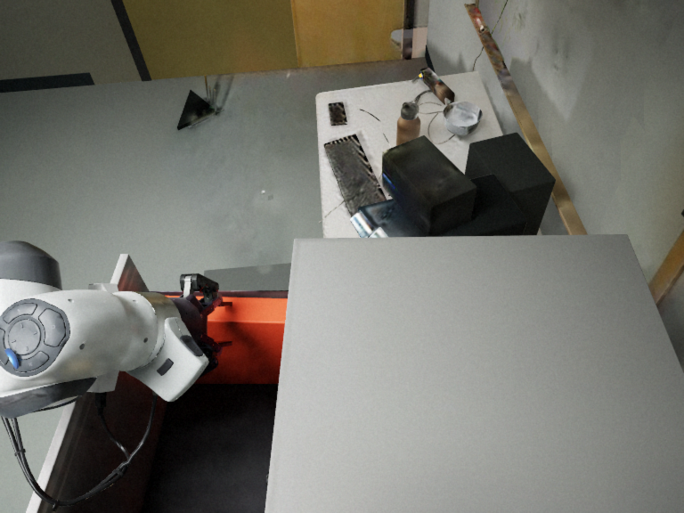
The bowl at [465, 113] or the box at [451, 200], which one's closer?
It's the box.
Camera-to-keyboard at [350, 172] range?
The depth is 2.08 meters.
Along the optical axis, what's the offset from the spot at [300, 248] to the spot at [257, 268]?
1.98 meters more distance.
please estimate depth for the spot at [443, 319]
Somewhere near 0.67 meters.
